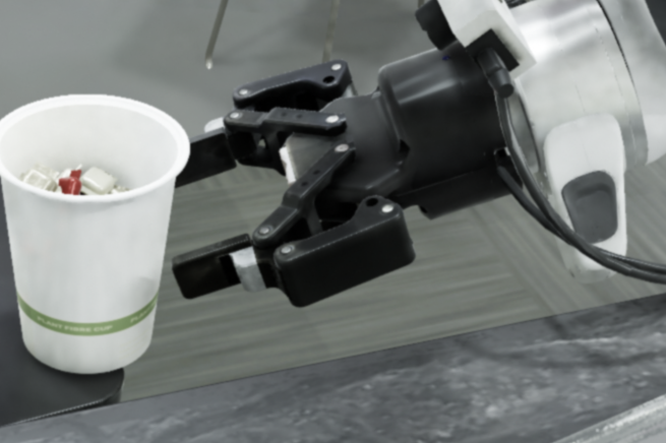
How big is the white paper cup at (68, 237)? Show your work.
Real size ≈ 12.9 cm
Endpoints: (43, 362), (99, 94)
Size in the image = √((99 - 43)² + (362 - 94)²) = 274 px
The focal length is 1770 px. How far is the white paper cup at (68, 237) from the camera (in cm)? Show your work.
Depth = focal length × real size / size in the image = 1770 × 12.9 / 274 = 83.3 cm
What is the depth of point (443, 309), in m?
2.333
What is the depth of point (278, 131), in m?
0.844
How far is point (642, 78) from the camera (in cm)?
76.7
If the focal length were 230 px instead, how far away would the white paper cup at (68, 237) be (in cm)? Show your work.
Depth = focal length × real size / size in the image = 230 × 12.9 / 274 = 10.8 cm
